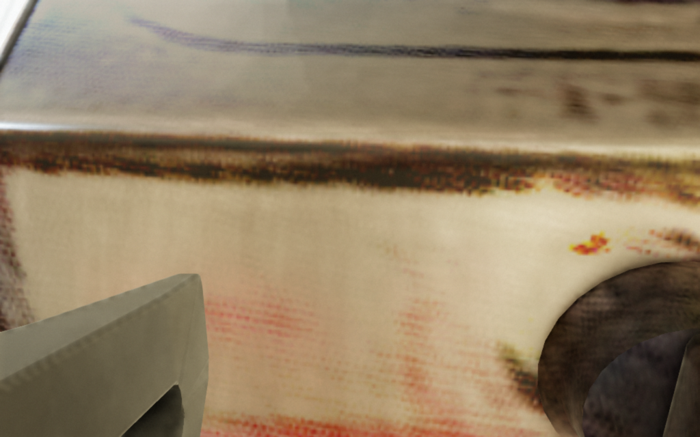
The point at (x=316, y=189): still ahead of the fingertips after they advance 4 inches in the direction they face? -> no
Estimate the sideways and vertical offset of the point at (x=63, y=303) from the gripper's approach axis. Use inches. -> Aligning the claw with the point at (x=63, y=303) in the gripper's frame takes 3.1 inches left and 1.5 inches down.
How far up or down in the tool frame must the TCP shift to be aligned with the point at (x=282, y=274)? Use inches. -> In the gripper's own frame, the vertical correction needed to align with the point at (x=282, y=274) is 1.2 inches down.
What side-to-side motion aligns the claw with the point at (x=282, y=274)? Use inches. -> Taken left-right from the claw, the point at (x=282, y=274) is located 1.1 inches left.
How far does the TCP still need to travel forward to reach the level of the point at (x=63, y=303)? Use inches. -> To be level with the point at (x=63, y=303), the gripper must still advance 2.7 inches.
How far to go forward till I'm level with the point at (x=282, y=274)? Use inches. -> Along where the gripper points, the separation between its tips and the point at (x=282, y=274) is 2.6 inches.
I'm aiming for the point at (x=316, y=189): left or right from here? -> The side of the gripper that the point at (x=316, y=189) is on is the left.
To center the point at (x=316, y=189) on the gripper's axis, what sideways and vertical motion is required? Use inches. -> The alignment correction needed for the point at (x=316, y=189) in the end effector's frame is 0.8 inches left and 0.4 inches down.
